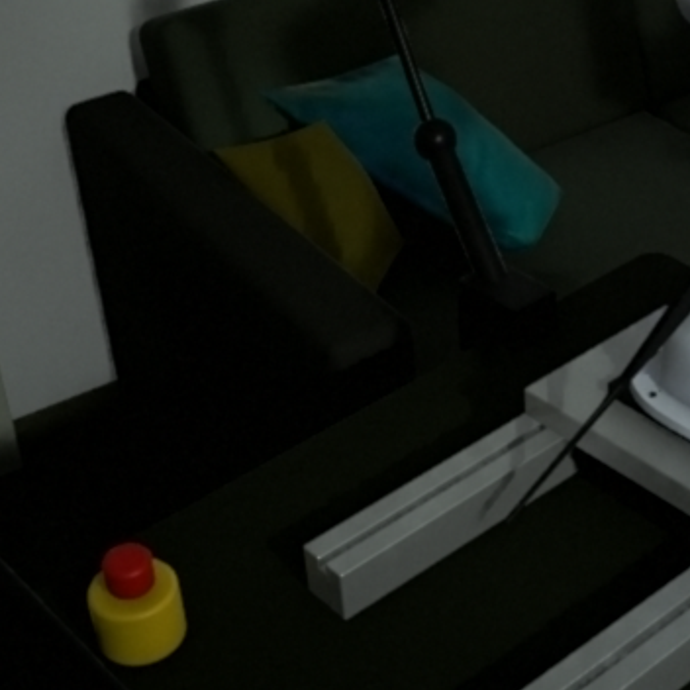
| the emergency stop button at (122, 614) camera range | 1.21 meters |
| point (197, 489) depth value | 2.42 meters |
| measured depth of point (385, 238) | 2.13 meters |
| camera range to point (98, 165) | 2.26 meters |
